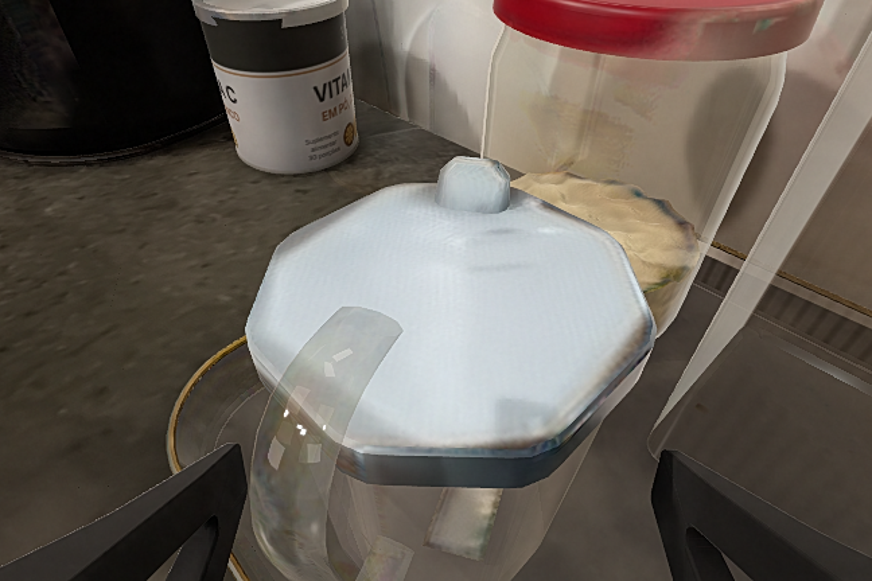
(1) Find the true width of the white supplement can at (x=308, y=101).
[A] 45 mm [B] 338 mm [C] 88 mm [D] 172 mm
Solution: C
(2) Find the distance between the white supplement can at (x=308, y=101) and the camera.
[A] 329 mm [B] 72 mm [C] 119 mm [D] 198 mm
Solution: A
